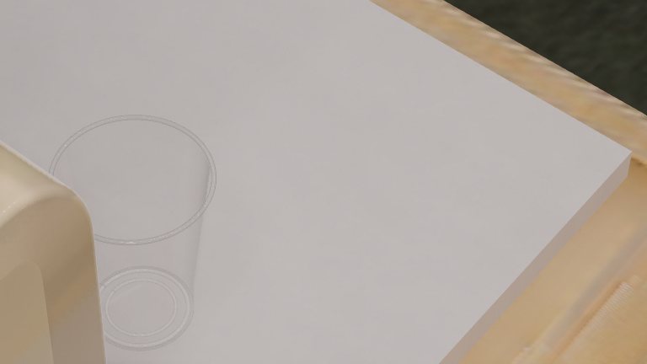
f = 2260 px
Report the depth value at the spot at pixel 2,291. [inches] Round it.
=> Close to 32 inches.
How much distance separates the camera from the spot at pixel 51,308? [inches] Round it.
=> Approximately 33 inches.
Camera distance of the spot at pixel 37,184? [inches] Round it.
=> Approximately 32 inches.
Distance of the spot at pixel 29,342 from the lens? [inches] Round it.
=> Its depth is about 33 inches.
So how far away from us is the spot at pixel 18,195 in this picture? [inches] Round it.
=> Roughly 31 inches from the viewpoint.
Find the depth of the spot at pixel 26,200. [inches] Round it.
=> I'd say 31 inches.
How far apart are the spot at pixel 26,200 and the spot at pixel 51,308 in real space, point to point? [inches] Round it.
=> It comes to 3 inches.
